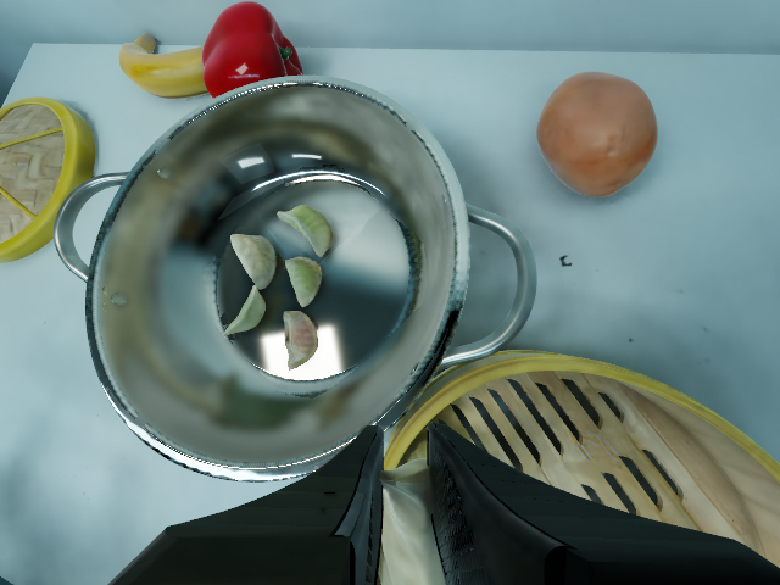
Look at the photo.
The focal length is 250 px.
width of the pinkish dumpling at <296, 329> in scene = 0.030 meters
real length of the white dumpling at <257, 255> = 0.047 meters
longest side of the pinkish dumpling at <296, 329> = 0.047 meters
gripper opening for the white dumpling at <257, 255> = 0.032 meters
